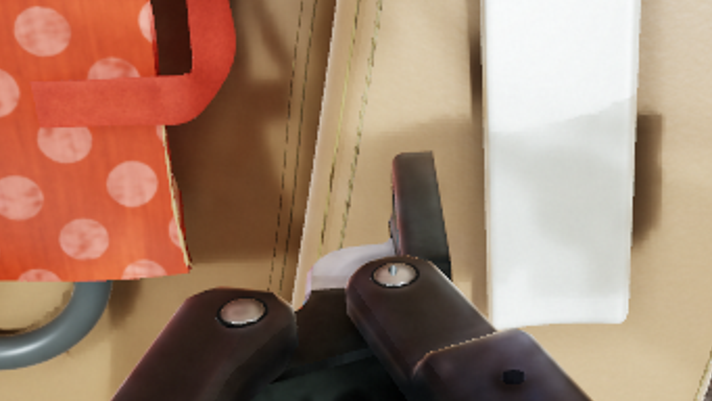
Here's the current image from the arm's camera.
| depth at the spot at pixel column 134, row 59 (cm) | 40.0 |
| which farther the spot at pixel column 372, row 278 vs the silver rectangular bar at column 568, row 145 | silver rectangular bar at column 568, row 145 |
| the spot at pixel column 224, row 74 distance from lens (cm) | 41.7 |
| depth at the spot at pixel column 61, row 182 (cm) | 42.0 |
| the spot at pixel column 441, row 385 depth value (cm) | 9.7 |
